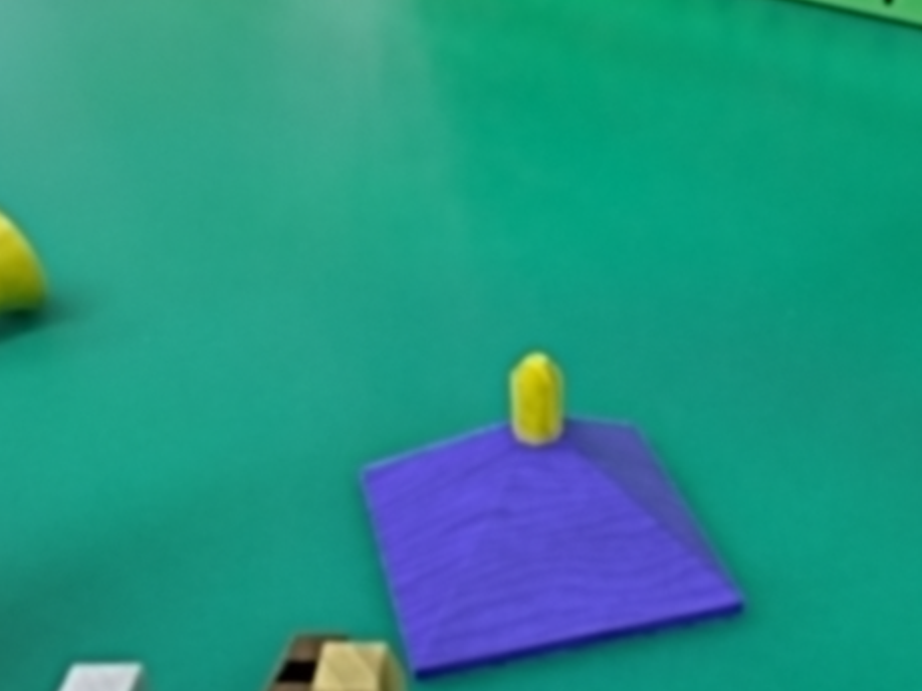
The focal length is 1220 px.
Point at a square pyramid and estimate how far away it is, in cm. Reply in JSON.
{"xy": [634, 558], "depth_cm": 34.7}
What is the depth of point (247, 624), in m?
0.350
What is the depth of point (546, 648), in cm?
33.7
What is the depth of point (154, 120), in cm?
71.2
